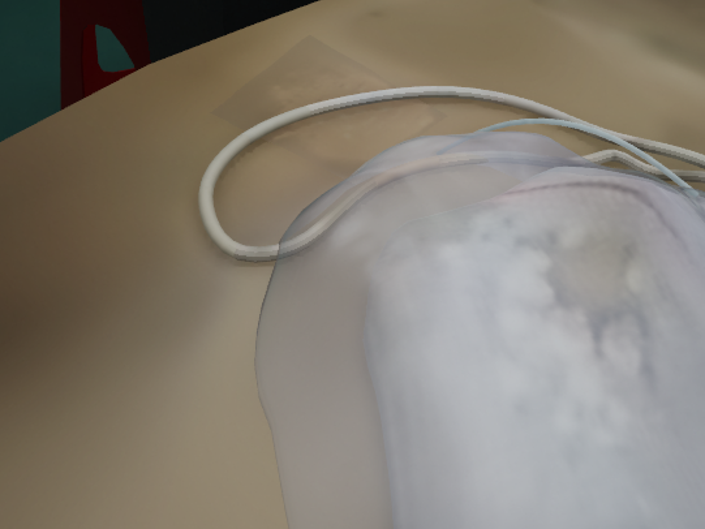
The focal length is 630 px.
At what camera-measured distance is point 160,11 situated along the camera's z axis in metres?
0.625

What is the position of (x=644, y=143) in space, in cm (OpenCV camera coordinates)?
(14.2, -5.9, 29.6)

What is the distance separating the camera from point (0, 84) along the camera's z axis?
148.2cm

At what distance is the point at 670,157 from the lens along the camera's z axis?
294 millimetres

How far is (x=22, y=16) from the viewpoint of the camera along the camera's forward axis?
65.94 inches

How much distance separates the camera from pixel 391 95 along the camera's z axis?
1.006ft

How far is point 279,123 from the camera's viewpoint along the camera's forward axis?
0.283 metres

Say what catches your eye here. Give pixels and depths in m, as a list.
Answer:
- white cord (227, 246): 0.235 m

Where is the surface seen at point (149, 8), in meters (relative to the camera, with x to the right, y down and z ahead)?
(-0.206, -0.261, 0.641)

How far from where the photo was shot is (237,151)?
27.0cm

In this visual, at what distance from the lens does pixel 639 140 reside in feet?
0.975
